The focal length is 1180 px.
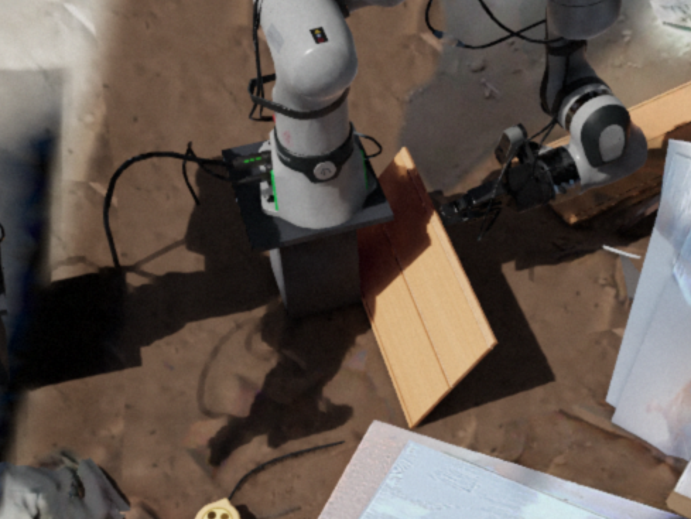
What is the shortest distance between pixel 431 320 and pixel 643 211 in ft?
1.49

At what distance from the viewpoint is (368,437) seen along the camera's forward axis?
178.5 centimetres

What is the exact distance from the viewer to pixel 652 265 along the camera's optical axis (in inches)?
71.26

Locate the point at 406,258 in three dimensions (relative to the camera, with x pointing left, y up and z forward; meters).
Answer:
(-0.102, 0.002, 1.979)

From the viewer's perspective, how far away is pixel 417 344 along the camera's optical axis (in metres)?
1.90

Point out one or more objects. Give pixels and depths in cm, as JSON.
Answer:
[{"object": "orange wooden plank", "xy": [406, 252], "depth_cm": 198.2}]

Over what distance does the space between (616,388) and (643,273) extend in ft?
0.62

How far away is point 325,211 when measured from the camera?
71.37 inches

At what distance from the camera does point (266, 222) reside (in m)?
1.84

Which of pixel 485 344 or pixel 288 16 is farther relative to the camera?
pixel 485 344

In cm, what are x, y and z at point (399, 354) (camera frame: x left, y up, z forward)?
(-8.8, -15.5, 193.1)

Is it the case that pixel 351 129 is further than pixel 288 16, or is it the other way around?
pixel 351 129

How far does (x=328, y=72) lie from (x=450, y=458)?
0.60 meters

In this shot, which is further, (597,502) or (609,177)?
(609,177)

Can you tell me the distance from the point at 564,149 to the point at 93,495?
920mm

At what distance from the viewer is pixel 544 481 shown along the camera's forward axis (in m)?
1.70

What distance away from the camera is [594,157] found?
187.1 centimetres

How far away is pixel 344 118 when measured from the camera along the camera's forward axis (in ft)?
5.65
